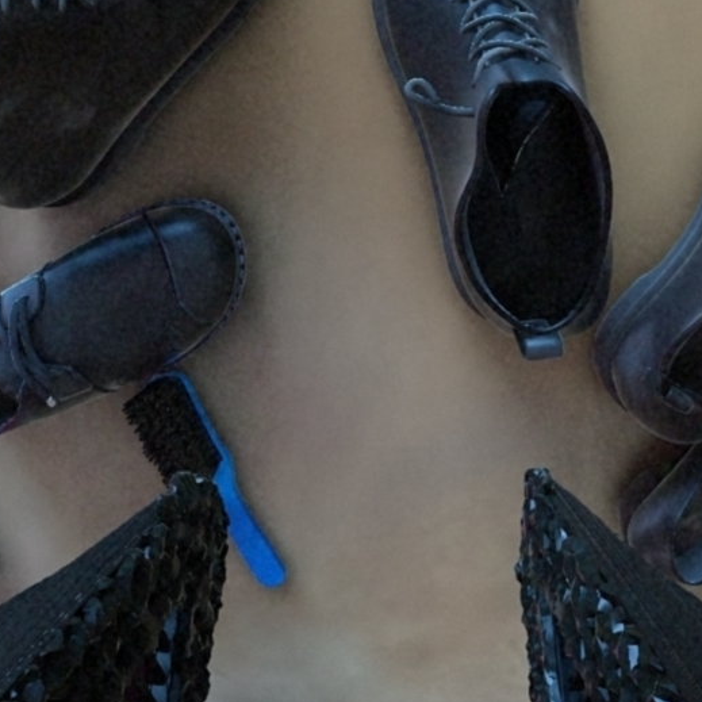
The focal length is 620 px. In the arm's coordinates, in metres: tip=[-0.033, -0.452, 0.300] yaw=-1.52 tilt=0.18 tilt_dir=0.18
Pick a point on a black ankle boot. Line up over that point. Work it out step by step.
Black ankle boot: at (491, 80)
Going straight down, the gripper lands at: (403, 236)
Error right in the picture ≈ 0.034 m
Error up in the picture ≈ 0.079 m
Picture right, in the arm's axes = (cos(yaw), sin(yaw)) = (cos(-1.52), sin(-1.52)) = (0.051, -0.999)
Picture up, in the arm's axes = (-sin(yaw), cos(yaw)) = (0.999, 0.051)
Move = error right * picture right + error up * picture up = 0.034 * (0.051, -0.999) + 0.079 * (0.999, 0.051) = (0.081, -0.030) m
New position = tip + move = (-0.033, -0.452) + (0.081, -0.030) = (0.048, -0.482) m
Length of the move = sqrt(0.081^2 + (-0.030)^2) = 0.086 m
Already lined up (within 0.02 m)? 0.086 >= 0.02, so no
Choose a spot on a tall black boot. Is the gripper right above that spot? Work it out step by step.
Tall black boot: at (0, 92)
Going straight down, the gripper lands at: (403, 236)
Error right in the picture ≈ -0.135 m
Error up in the picture ≈ 0.087 m
Picture right, in the arm's axes = (cos(yaw), sin(yaw)) = (cos(-1.52), sin(-1.52)) = (0.051, -0.999)
Picture up, in the arm's axes = (-sin(yaw), cos(yaw)) = (0.999, 0.051)
Move = error right * picture right + error up * picture up = -0.135 * (0.051, -0.999) + 0.087 * (0.999, 0.051) = (0.080, 0.139) m
New position = tip + move = (-0.033, -0.452) + (0.080, 0.139) = (0.047, -0.313) m
Length of the move = sqrt(0.080^2 + 0.139^2) = 0.160 m
Lined up (within 0.02 m)? 0.160 >= 0.02, so no
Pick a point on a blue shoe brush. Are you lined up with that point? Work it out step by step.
Blue shoe brush: at (176, 413)
Going straight down, the gripper lands at: (403, 236)
Error right in the picture ≈ -0.137 m
Error up in the picture ≈ -0.098 m
Picture right, in the arm's axes = (cos(yaw), sin(yaw)) = (cos(-1.52), sin(-1.52)) = (0.051, -0.999)
Picture up, in the arm's axes = (-sin(yaw), cos(yaw)) = (0.999, 0.051)
Move = error right * picture right + error up * picture up = -0.137 * (0.051, -0.999) + (-0.098) * (0.999, 0.051) = (-0.105, 0.132) m
New position = tip + move = (-0.033, -0.452) + (-0.105, 0.132) = (-0.138, -0.320) m
Length of the move = sqrt((-0.105)^2 + 0.132^2) = 0.169 m
Lined up (within 0.02 m)? 0.169 >= 0.02, so no
